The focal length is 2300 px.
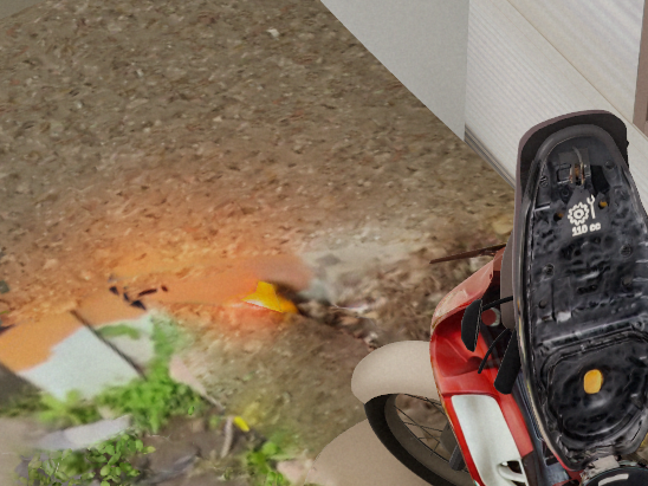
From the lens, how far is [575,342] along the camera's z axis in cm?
421.5

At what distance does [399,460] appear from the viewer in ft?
16.775

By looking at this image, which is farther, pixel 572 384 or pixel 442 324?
pixel 442 324

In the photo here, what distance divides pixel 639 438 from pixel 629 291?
301 mm

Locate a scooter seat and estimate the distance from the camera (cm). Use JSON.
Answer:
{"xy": [593, 405], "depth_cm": 429.0}

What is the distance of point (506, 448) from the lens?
4584 mm

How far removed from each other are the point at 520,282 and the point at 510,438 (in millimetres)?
558

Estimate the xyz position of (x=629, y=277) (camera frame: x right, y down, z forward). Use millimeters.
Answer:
(564, 63, 4222)

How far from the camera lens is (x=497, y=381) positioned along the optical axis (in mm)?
4208

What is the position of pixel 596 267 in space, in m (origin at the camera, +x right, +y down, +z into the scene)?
(0.498, 0.045, 4.184)

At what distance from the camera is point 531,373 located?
4174 mm

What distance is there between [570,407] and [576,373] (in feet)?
0.236

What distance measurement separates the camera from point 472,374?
179.81 inches

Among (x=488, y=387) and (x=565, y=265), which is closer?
(x=565, y=265)

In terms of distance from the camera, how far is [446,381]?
4.580 m

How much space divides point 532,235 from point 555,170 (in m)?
0.123

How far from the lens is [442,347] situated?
180.26 inches
